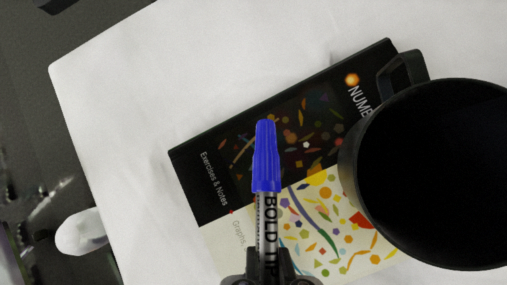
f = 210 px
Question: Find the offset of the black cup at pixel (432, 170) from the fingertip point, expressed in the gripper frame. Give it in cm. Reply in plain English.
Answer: It needs 17.0 centimeters right, 5.0 centimeters up and 7.7 centimeters forward.

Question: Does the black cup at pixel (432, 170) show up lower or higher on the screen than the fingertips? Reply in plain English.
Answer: The black cup at pixel (432, 170) is higher in the image.

